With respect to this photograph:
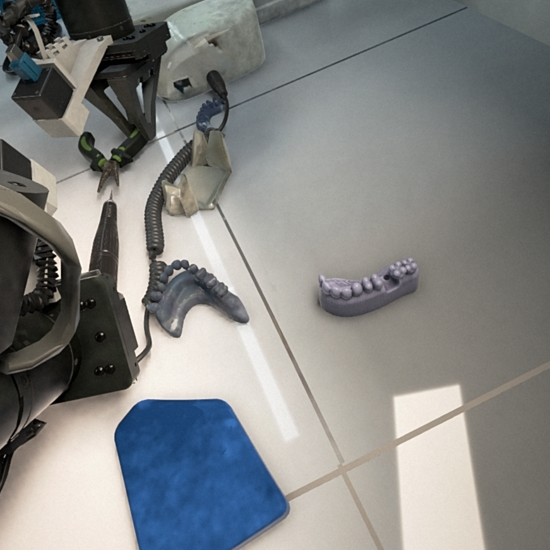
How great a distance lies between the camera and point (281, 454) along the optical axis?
247mm

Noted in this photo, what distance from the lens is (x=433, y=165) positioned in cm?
35.5

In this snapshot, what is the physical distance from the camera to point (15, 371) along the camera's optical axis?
158 mm

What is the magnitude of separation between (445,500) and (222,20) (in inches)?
18.92

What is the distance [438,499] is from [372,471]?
34 mm

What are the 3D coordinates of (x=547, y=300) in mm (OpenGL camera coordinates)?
(173, -16, -271)

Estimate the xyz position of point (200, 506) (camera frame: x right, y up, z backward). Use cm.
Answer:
(-4.1, -12.5, -22.8)

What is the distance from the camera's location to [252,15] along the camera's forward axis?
45.8 cm

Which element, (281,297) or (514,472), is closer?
(514,472)

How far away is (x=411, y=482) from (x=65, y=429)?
220 millimetres

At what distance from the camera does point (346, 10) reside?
1.778ft

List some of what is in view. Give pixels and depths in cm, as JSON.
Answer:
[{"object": "purple-grey dental model", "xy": [357, 294], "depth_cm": 26.8}, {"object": "blue slab", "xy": [220, 479], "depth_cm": 23.5}, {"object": "blue-grey dental model", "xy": [211, 295], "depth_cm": 30.1}, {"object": "black micromotor handpiece", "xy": [104, 252], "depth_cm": 33.9}]

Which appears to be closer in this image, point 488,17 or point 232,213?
point 232,213

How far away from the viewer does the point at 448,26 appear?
0.474 m

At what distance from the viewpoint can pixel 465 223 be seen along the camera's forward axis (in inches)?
12.43

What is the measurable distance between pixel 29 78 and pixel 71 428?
253 millimetres

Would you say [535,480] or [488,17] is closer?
[535,480]

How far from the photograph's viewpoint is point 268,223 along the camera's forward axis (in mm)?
353
